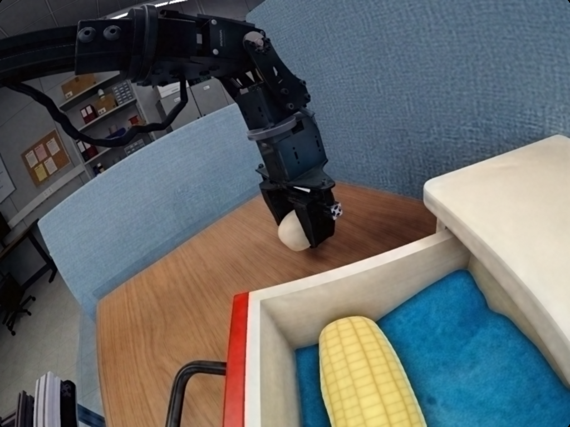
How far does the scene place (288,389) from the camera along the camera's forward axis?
0.085 meters

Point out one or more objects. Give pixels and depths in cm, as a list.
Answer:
- beige potato (297, 242): 20.6 cm
- yellow corn cob (377, 395): 5.7 cm

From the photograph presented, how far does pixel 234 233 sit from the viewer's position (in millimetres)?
317

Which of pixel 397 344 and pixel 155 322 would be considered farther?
pixel 155 322

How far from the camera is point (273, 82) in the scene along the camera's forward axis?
149 millimetres

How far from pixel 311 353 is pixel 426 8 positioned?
272mm

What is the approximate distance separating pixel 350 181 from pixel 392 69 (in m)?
0.177

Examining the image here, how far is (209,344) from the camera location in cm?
17.8

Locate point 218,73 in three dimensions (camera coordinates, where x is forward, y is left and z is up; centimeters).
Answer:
(14.6, 4.6, 9.7)

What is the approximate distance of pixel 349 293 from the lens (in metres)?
0.096

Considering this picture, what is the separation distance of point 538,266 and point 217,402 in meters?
0.191

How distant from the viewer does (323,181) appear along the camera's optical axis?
164mm

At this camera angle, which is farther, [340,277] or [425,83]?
[425,83]

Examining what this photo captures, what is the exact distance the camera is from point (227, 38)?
123 millimetres

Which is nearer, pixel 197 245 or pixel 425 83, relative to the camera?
pixel 425 83

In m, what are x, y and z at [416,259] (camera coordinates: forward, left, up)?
(0.090, -0.054, -0.019)

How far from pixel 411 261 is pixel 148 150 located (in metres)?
0.451

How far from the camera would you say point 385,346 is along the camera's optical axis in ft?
0.245
